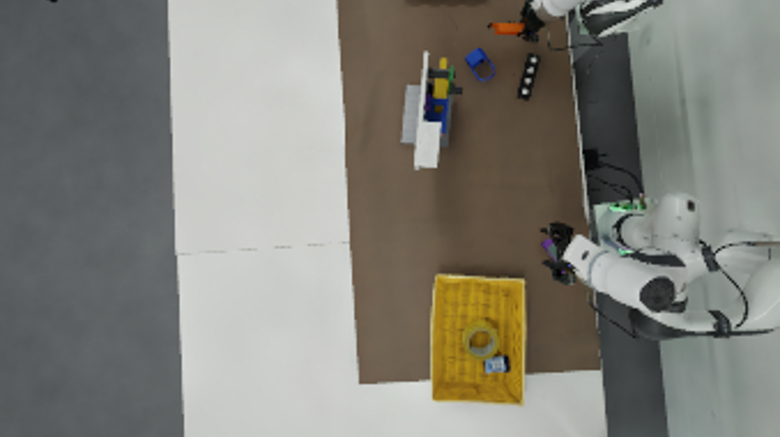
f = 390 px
Ignore everything else; how wide is the yellow basket at (452, 366)? Round it. Answer: 30cm
What distance separates the yellow basket at (452, 366) from the camera? Round it. Answer: 128cm
